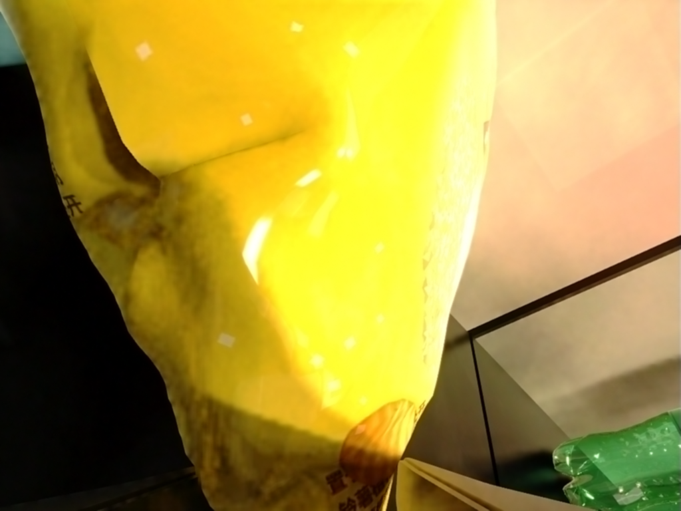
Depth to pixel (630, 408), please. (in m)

0.395 meters

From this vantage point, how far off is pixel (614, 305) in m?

0.322 meters

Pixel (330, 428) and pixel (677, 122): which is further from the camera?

pixel (677, 122)

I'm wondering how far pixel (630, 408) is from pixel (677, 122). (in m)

0.284 meters

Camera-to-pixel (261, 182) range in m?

0.052 meters

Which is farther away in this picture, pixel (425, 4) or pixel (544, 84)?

pixel (544, 84)

